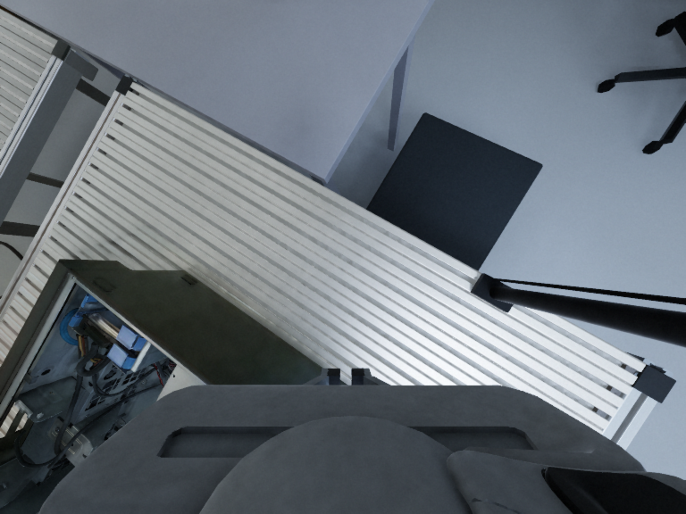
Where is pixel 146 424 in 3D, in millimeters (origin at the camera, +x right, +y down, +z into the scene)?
(-84, 72, 93)

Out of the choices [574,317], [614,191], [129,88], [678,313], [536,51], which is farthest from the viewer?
[536,51]

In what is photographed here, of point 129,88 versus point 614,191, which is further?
point 614,191

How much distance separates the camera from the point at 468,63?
119.2cm

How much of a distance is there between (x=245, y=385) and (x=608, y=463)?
15.0 cm

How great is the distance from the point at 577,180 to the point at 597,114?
0.35 m

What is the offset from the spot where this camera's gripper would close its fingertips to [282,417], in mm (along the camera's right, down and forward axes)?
(-29, -26, -79)

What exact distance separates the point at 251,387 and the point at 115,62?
2.742 ft

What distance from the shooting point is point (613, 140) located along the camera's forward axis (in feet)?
3.49

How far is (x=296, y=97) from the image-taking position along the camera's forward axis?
1.451ft

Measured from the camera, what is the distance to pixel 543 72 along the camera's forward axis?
3.708 feet

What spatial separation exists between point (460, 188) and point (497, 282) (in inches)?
20.55

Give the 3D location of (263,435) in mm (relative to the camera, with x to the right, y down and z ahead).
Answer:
(-33, 74, 90)

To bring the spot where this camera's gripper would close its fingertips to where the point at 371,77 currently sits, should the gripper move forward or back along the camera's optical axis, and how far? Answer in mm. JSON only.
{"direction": "forward", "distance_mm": 244}

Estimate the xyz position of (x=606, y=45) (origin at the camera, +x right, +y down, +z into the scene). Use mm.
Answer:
(1331, -1069, 1093)

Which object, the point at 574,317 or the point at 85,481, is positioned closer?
the point at 85,481

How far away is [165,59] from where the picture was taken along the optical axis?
1.635 ft

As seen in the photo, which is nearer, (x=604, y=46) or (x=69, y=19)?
(x=69, y=19)

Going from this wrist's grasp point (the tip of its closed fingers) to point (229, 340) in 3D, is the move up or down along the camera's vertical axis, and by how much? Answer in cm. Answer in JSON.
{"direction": "down", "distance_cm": 2.8}

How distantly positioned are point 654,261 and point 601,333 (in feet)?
1.34

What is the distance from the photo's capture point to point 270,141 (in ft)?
1.46

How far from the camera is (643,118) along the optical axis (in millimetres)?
1050

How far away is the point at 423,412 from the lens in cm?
10.1

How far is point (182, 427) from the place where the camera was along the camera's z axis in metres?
0.09

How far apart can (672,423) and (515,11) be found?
84.83 inches

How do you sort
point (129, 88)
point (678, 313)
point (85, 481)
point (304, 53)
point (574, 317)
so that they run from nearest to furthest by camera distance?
point (85, 481) → point (678, 313) → point (574, 317) → point (304, 53) → point (129, 88)

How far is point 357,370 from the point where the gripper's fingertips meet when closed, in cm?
1.6
